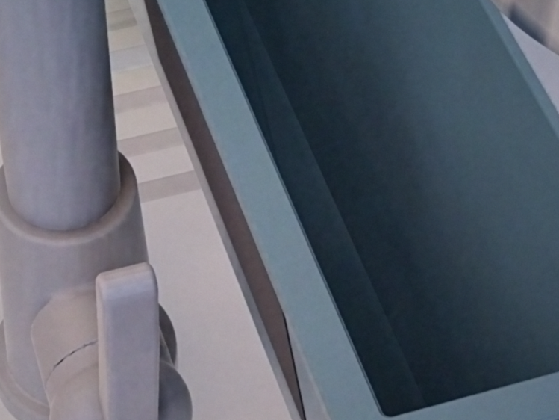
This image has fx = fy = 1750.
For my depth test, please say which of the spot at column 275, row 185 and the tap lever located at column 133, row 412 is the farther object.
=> The tap lever located at column 133, row 412
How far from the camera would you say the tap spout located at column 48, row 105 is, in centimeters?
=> 37.7 cm
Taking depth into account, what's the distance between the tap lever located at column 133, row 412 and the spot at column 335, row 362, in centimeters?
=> 13.3 cm
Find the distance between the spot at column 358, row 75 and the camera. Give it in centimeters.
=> 39.9 cm
